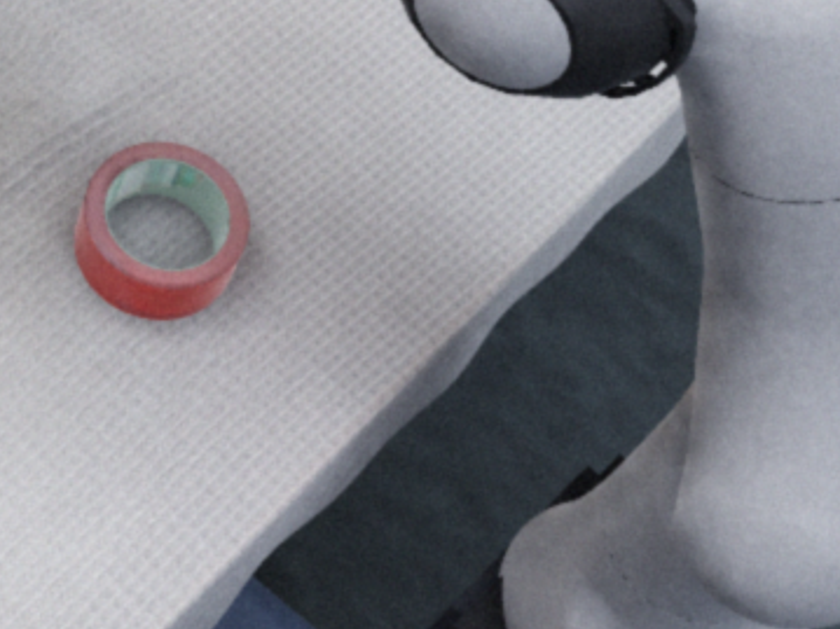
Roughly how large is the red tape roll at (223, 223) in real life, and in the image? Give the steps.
Actual size ≈ 11.4 cm
Opposite edges: (133, 315), (189, 147)
Size in pixels = √((189 - 133)² + (315 - 147)²) = 177 px
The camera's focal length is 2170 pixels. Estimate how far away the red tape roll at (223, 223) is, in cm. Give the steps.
Distance = focal length × actual size / size in pixels = 2170 × 11.4 / 177 = 139.8 cm
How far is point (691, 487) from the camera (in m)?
1.01
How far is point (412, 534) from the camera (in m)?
2.16
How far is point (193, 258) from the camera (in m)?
1.41
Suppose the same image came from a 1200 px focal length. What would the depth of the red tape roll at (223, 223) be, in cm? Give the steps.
Distance = focal length × actual size / size in pixels = 1200 × 11.4 / 177 = 77.3 cm
